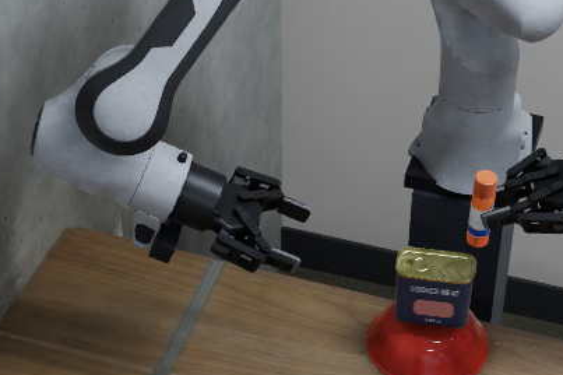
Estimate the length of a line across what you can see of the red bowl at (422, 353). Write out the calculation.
True span ≈ 16.2 cm
Edge pixels: (366, 340), (488, 354)
Span in pixels = sqrt((488 - 366)^2 + (354 - 340)^2) = 123 px
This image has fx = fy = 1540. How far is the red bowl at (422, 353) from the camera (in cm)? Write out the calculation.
Depth = focal length * true span / span in pixels = 1540 * 16.2 / 123 = 202.8 cm
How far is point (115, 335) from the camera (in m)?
2.00
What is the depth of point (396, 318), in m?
2.00
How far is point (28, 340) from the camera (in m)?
1.98
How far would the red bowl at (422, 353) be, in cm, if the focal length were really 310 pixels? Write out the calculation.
Depth = focal length * true span / span in pixels = 310 * 16.2 / 123 = 40.8 cm
